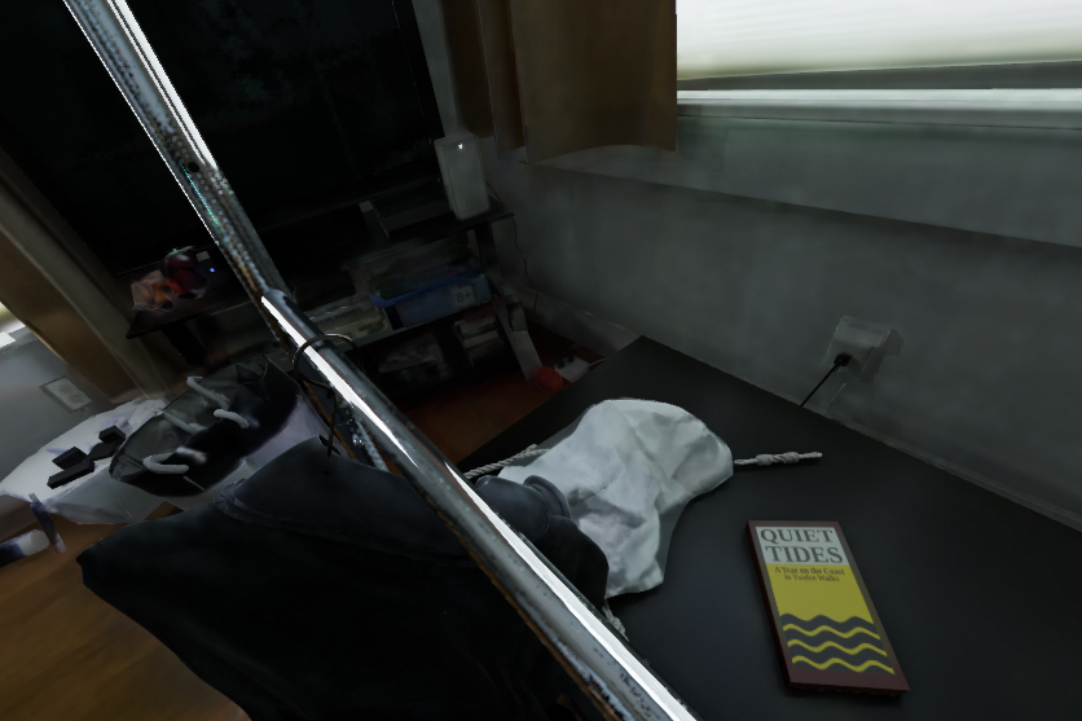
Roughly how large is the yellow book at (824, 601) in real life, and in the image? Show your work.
Physical span ≈ 18.7 cm
Endpoints: (804, 520), (848, 692)
Apparent span = √((848 − 804)² + (692 − 520)²) = 178 px
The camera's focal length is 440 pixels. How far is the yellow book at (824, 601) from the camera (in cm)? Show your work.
Depth = focal length × physical span / apparent span = 440 × 18.7 / 178 = 46.2 cm
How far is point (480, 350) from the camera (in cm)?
156.1
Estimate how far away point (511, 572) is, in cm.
13.1
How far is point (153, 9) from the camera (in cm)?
91.3
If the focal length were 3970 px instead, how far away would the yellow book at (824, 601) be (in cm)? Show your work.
Depth = focal length × physical span / apparent span = 3970 × 18.7 / 178 = 417.1 cm
